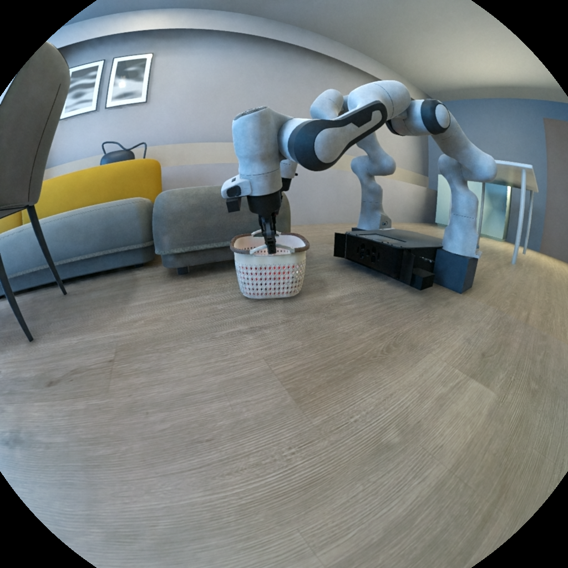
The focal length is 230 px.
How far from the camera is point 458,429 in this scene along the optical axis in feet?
0.772

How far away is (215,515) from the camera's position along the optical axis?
0.158 meters

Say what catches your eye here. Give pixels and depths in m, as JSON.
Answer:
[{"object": "chair", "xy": [34, 192], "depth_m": 0.423}]

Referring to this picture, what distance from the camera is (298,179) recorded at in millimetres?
2121

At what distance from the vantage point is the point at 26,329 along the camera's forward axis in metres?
0.367

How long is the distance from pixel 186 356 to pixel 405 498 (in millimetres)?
441

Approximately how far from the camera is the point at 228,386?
361 millimetres

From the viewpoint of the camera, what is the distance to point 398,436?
25.2 cm

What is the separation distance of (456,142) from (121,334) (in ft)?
3.629

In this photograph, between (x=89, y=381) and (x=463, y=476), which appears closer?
(x=463, y=476)

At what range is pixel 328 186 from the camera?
2292mm

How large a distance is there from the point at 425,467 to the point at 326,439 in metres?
0.144

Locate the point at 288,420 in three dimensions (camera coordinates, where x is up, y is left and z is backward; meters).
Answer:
(-0.196, -0.007, -0.298)

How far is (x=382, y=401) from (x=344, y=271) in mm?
652

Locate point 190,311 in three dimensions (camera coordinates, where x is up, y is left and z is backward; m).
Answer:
(-0.076, 0.257, -0.608)

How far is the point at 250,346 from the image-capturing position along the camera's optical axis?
47.0 centimetres

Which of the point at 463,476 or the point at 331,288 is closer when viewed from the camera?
the point at 463,476
